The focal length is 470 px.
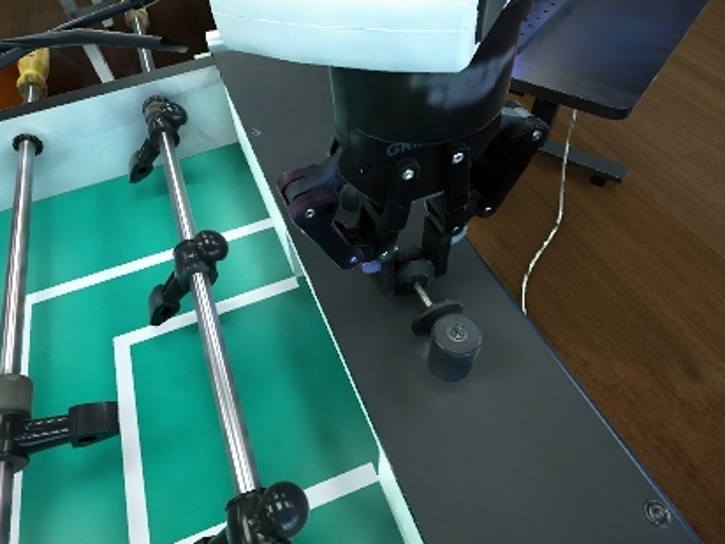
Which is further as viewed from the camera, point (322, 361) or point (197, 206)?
point (197, 206)

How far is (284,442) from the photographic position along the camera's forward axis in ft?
1.207

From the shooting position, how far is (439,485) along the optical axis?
242mm

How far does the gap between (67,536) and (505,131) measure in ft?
1.304

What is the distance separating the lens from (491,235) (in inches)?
58.21

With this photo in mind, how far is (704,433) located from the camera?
112.5 centimetres

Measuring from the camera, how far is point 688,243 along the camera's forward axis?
1.452 meters

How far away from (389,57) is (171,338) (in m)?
0.388

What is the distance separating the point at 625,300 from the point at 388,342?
4.106ft

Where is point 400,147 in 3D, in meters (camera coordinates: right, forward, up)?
(0.016, 0.206, 0.055)

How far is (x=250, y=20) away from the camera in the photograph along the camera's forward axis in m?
0.105

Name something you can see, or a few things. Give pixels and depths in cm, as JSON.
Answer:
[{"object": "score counter", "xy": [447, 363], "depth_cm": 25.7}, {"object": "defence rod", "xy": [2, 456], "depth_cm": 27.5}]

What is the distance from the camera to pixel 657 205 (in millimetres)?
1547

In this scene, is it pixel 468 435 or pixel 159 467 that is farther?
pixel 159 467

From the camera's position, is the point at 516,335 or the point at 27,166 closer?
the point at 516,335

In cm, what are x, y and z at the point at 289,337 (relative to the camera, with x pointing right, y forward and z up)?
(-6.9, 42.4, -5.9)

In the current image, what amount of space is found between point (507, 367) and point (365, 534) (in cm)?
16.0

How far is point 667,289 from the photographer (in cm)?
135.6
